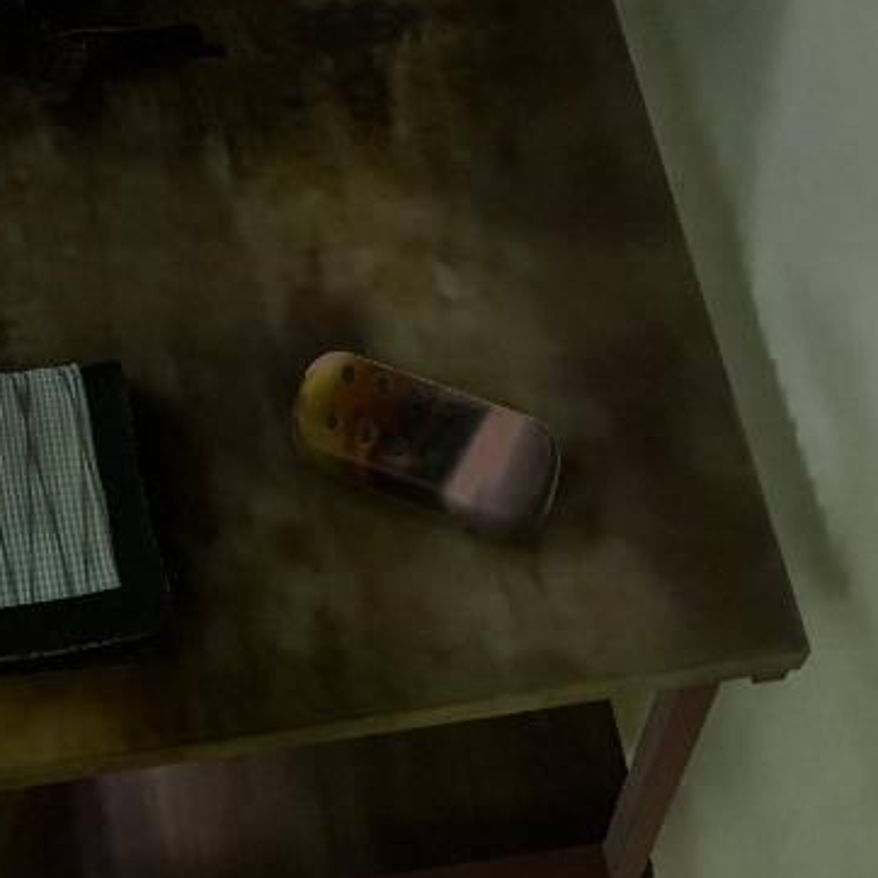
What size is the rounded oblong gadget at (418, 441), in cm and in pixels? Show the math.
True size ≈ 9.7 cm
Edge pixels: (297, 397), (555, 491)
Size in pixels = √((555 - 297)² + (491 - 397)²) = 275 px
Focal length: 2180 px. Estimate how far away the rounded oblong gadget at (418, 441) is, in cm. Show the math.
Depth = focal length · true size / size in pixels = 2180 · 9.7 / 275 = 76.9 cm
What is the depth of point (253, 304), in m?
0.822
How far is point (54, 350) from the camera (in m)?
0.816
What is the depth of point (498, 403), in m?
0.796
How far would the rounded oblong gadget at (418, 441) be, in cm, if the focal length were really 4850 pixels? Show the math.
Depth = focal length · true size / size in pixels = 4850 · 9.7 / 275 = 171.1 cm
